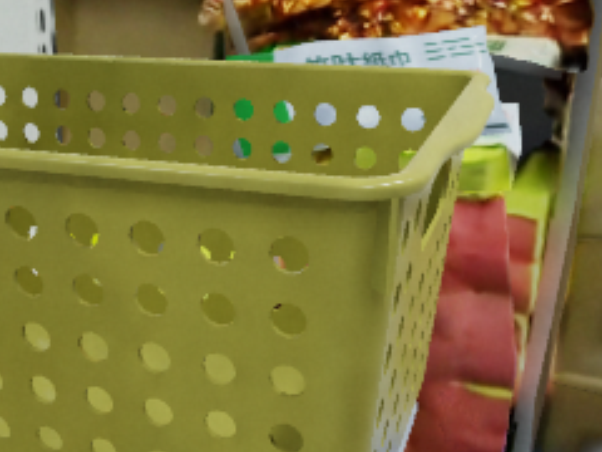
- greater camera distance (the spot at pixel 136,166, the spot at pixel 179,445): The spot at pixel 179,445
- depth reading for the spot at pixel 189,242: 18.3 centimeters
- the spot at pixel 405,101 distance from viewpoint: 31.7 centimeters
